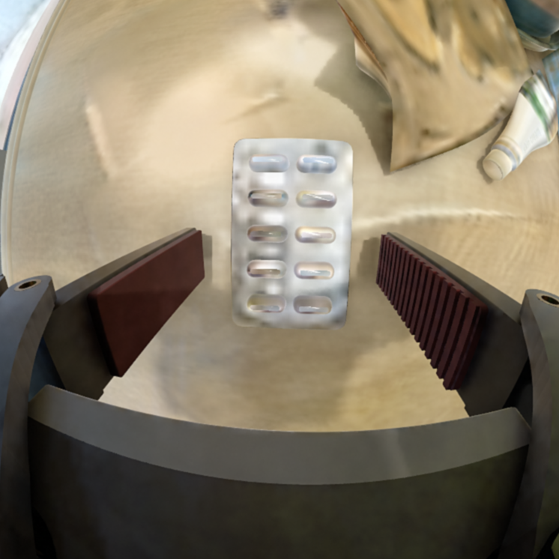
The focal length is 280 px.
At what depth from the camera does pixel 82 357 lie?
4.5 centimetres

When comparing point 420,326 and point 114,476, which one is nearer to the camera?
point 114,476

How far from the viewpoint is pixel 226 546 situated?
11 mm

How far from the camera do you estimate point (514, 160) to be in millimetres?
101

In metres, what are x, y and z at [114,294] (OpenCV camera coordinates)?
(-0.036, 0.003, 0.053)

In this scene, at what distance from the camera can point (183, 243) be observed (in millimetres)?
93

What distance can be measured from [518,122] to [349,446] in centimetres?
18.9

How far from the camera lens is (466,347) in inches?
1.85

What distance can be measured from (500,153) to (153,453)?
0.172m

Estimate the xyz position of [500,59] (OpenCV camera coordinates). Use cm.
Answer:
(13.4, -13.4, 9.1)

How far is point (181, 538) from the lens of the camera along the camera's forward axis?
0.43 inches

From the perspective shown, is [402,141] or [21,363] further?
[402,141]

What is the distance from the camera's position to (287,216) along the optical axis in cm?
12.9

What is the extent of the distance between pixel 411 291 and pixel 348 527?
7.6cm

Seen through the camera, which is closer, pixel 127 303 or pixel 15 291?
pixel 15 291

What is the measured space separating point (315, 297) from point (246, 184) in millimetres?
64

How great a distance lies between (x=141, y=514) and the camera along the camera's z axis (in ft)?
0.039
